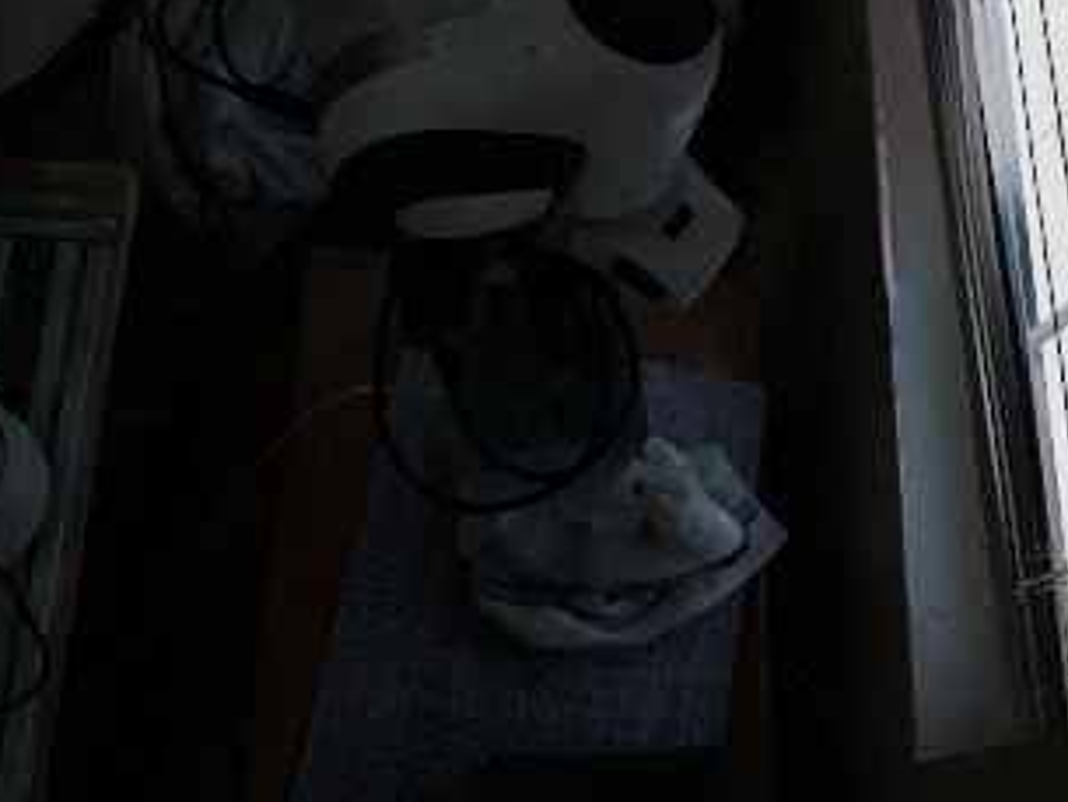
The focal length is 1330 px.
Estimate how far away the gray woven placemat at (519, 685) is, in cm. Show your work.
True span ≈ 32.9 cm
Endpoints: (329, 639), (724, 736)
Span in the image = √((724 − 329)² + (736 − 639)²) = 407 px
Depth = focal length × true span / span in the image = 1330 × 32.9 / 407 = 107.5 cm
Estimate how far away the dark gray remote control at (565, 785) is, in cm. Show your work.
True span ≈ 11.1 cm
Endpoints: (490, 788), (633, 783)
Span in the image = √((633 − 490)² + (788 − 783)²) = 143 px
Depth = focal length × true span / span in the image = 1330 × 11.1 / 143 = 103.2 cm
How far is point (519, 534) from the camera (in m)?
1.047
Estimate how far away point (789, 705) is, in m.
1.311
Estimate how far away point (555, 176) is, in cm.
56.7
